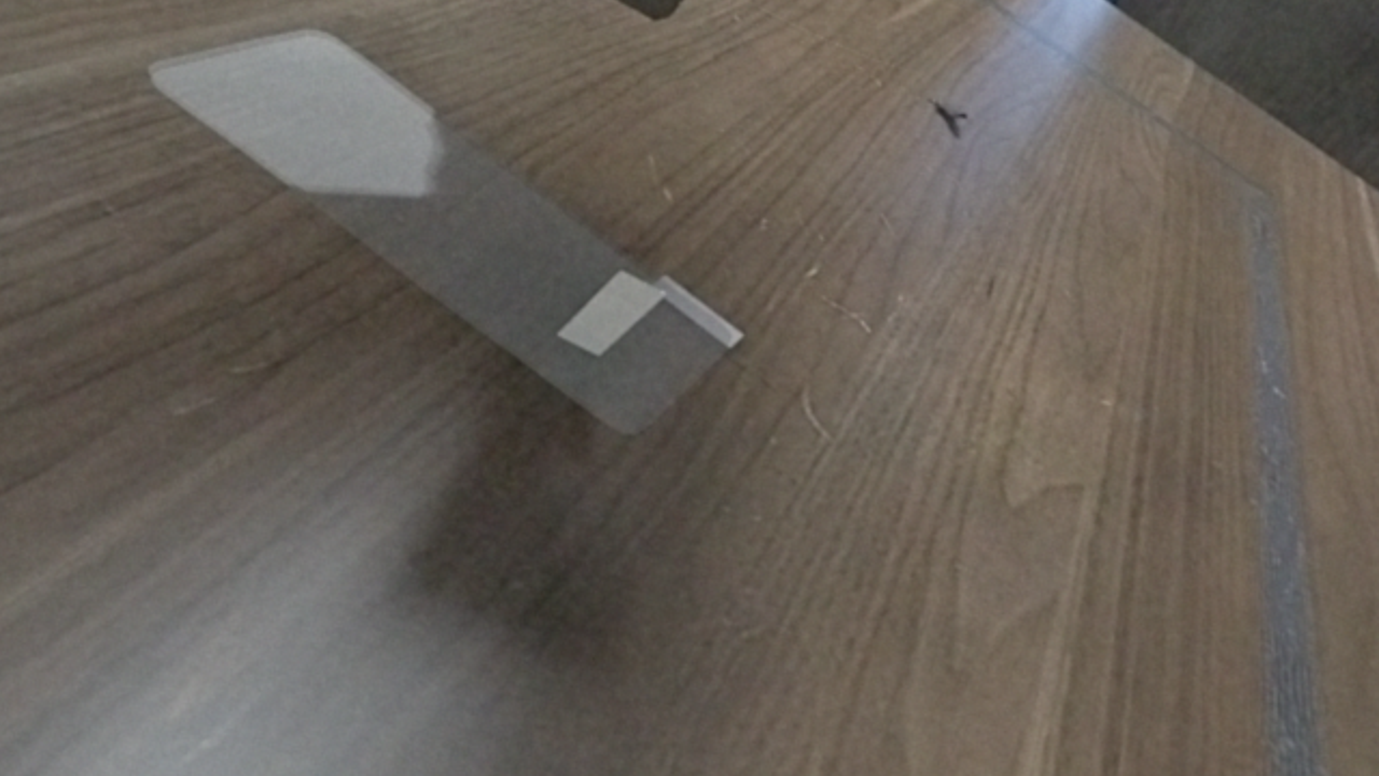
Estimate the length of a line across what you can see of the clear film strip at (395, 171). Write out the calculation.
Real size: about 15.2 cm
Opposite edges: (225, 45), (684, 385)
Size in the image = sqrt((684 - 225)^2 + (385 - 45)^2) = 571 px
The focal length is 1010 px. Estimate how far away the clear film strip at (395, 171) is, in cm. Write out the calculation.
Depth = focal length * real size / size in the image = 1010 * 15.2 / 571 = 26.9 cm
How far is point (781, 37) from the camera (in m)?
0.46
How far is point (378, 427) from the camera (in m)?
0.21
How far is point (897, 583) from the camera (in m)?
0.26
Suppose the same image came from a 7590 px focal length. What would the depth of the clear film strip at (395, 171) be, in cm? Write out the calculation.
Depth = focal length * real size / size in the image = 7590 * 15.2 / 571 = 202.0 cm
